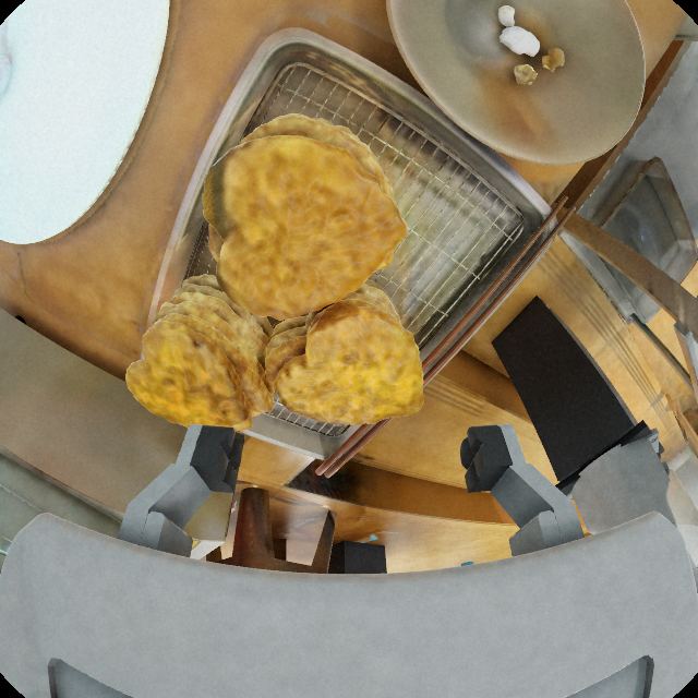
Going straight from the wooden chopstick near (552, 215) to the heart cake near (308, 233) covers 0.210m.
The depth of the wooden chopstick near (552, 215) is 0.231m.
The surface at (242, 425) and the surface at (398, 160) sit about 0.272m from each other.
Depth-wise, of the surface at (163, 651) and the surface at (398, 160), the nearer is the surface at (163, 651).
